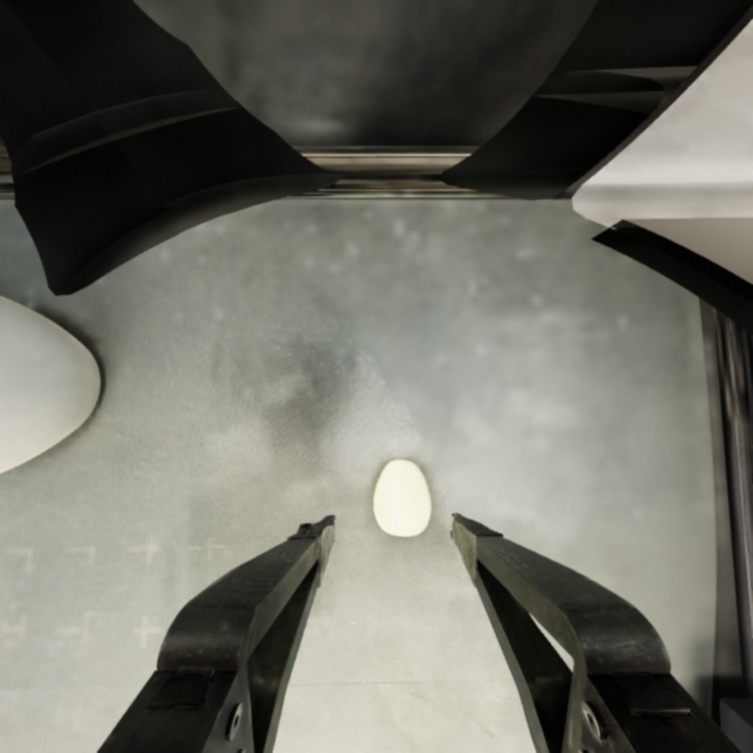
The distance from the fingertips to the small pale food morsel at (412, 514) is 25 mm.
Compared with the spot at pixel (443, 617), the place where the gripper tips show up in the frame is higher.
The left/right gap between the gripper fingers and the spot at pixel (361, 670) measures 19 mm to the left.
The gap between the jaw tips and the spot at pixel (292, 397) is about 101 mm.
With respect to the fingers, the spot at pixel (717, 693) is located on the right.
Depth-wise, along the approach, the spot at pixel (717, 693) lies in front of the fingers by 6 mm.
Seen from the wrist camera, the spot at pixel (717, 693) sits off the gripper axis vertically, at 128 mm down.
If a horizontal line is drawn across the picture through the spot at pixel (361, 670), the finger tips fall above it.
